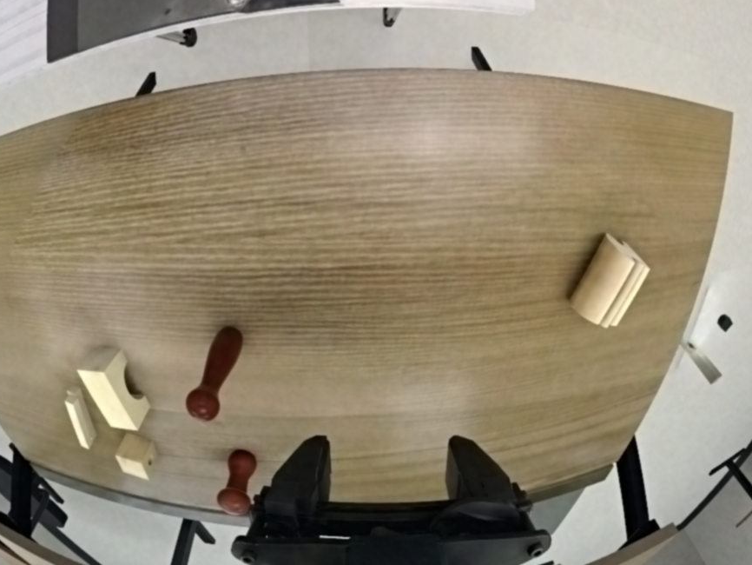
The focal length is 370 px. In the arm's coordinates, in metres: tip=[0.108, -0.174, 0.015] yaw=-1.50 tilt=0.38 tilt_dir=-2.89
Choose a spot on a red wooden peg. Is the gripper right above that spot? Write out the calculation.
Red wooden peg: at (239, 481)
Spot straight below the gripper: (374, 341)
Gap right in the image ≈ -0.110 m
Gap up in the image ≈ -0.121 m
Image right, in the arm's axes = (cos(yaw), sin(yaw)) = (cos(-1.50), sin(-1.50)) = (0.071, -0.997)
Image up, in the arm's axes = (-sin(yaw), cos(yaw)) = (0.997, 0.071)
Move = gap right × image right + gap up × image up = -0.110 × (0.071, -0.997) + (-0.121) × (0.997, 0.071) = (-0.128, 0.101) m
Target = tip + move = (0.108, -0.174) + (-0.128, 0.101) = (-0.020, -0.073) m
Length of the move = √((-0.128)² + 0.101²) = 0.163 m
Lined up (within 0.02 m)? 0.163 ≥ 0.02, so no
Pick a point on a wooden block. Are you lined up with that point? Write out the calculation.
Wooden block: at (110, 392)
Spot straight below the gripper: (374, 341)
Gap right in the image ≈ -0.192 m
Gap up in the image ≈ -0.033 m
Image right, in the arm's axes = (cos(yaw), sin(yaw)) = (cos(-1.50), sin(-1.50)) = (0.071, -0.997)
Image up, in the arm's axes = (-sin(yaw), cos(yaw)) = (0.997, 0.071)
Move = gap right × image right + gap up × image up = -0.192 × (0.071, -0.997) + (-0.033) × (0.997, 0.071) = (-0.047, 0.189) m
Target = tip + move = (0.108, -0.174) + (-0.047, 0.189) = (0.061, 0.015) m
Length of the move = √((-0.047)² + 0.189²) = 0.195 m
Lined up (within 0.02 m)? 0.195 ≥ 0.02, so no
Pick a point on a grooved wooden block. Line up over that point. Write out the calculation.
Grooved wooden block: at (608, 257)
Spot straight below the gripper: (374, 341)
Gap right in the image ≈ 0.145 m
Gap up in the image ≈ 0.061 m
Image right, in the arm's axes = (cos(yaw), sin(yaw)) = (cos(-1.50), sin(-1.50)) = (0.071, -0.997)
Image up, in the arm's axes = (-sin(yaw), cos(yaw)) = (0.997, 0.071)
Move = gap right × image right + gap up × image up = 0.145 × (0.071, -0.997) + 0.061 × (0.997, 0.071) = (0.071, -0.140) m
Target = tip + move = (0.108, -0.174) + (0.071, -0.140) = (0.179, -0.314) m
Length of the move = √(0.071² + (-0.140)²) = 0.157 m
Already lined up (within 0.02 m)? 0.157 ≥ 0.02, so no
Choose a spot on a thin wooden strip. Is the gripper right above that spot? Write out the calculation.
Thin wooden strip: at (76, 414)
Spot straight below the gripper: (374, 341)
Gap right in the image ≈ -0.263 m
Gap up in the image ≈ -0.081 m
Image right, in the arm's axes = (cos(yaw), sin(yaw)) = (cos(-1.50), sin(-1.50)) = (0.071, -0.997)
Image up, in the arm's axes = (-sin(yaw), cos(yaw)) = (0.997, 0.071)
Move = gap right × image right + gap up × image up = -0.263 × (0.071, -0.997) + (-0.081) × (0.997, 0.071) = (-0.099, 0.256) m
Target = tip + move = (0.108, -0.174) + (-0.099, 0.256) = (0.009, 0.082) m
Length of the move = √((-0.099)² + 0.256²) = 0.274 m
Lined up (within 0.02 m)? 0.274 ≥ 0.02, so no
